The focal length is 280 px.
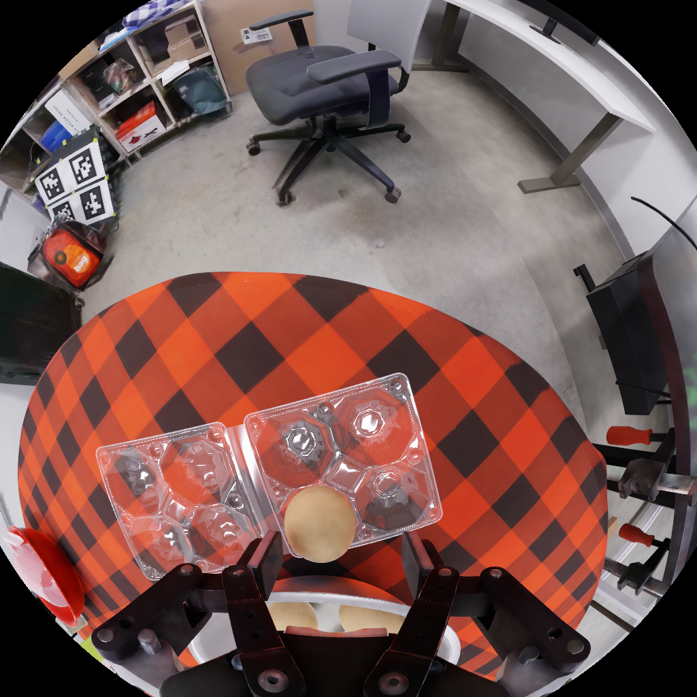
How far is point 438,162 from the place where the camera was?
1.09 meters

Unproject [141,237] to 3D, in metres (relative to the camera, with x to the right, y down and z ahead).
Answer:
(-1.010, -0.542, 1.003)

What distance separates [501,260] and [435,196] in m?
0.40

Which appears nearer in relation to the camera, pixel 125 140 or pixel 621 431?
pixel 621 431

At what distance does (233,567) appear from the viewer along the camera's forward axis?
0.255ft

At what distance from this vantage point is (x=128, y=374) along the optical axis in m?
0.19

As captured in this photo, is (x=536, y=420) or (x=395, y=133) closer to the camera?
(x=536, y=420)

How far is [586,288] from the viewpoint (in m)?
1.02

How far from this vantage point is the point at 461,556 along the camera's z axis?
17.5 centimetres

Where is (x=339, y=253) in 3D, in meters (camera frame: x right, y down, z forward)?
(-0.032, -0.358, 0.999)

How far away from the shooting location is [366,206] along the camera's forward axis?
103.3 cm

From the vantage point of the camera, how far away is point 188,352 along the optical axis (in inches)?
7.64

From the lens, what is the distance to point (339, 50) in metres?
0.63

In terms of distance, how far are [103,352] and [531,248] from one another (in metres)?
1.46

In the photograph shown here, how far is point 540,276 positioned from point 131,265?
190.8cm

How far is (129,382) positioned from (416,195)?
3.973ft

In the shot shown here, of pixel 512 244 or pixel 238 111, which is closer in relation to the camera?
pixel 512 244
